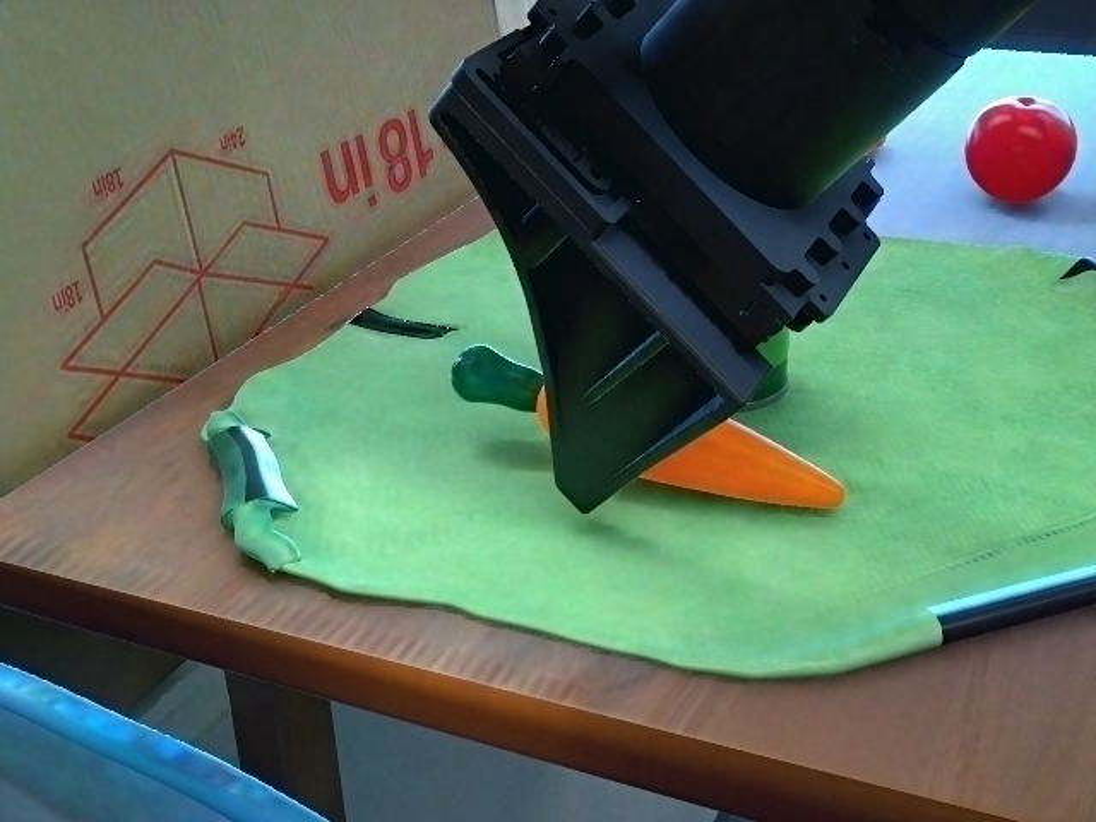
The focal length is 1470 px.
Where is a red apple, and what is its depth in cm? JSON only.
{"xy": [1026, 158], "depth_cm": 60.2}
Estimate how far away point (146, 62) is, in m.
0.485
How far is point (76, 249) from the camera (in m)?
0.461
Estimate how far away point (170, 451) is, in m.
0.456
